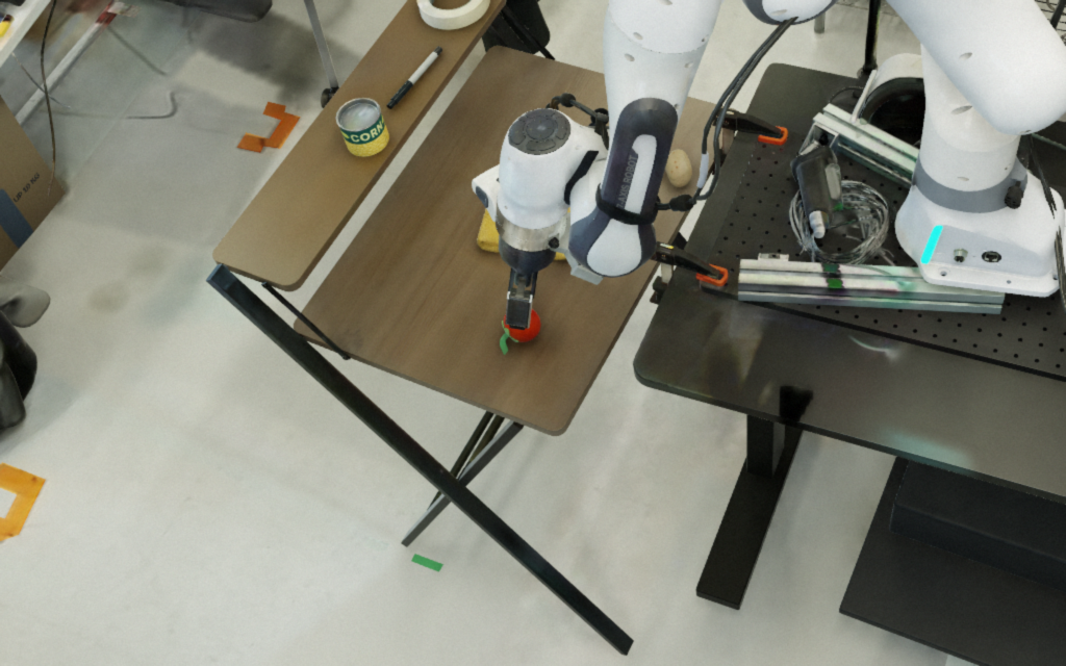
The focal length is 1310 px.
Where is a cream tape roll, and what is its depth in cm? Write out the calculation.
Pixel: (453, 22)
Endpoints: (420, 15), (482, 15)
Size in pixels = 482 - 420 = 62 px
Actual size: about 9.7 cm
Distance = focal length * actual size / size in pixels = 1310 * 9.7 / 62 = 205.0 cm
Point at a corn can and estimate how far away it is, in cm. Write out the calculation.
Pixel: (361, 113)
Endpoints: (353, 98), (371, 154)
Size in pixels = sqrt((371 - 353)^2 + (154 - 98)^2) = 59 px
Actual size: about 8.5 cm
Distance = focal length * actual size / size in pixels = 1310 * 8.5 / 59 = 188.7 cm
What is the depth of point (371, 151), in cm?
189.5
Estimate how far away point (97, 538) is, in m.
2.571
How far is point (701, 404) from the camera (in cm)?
255.8
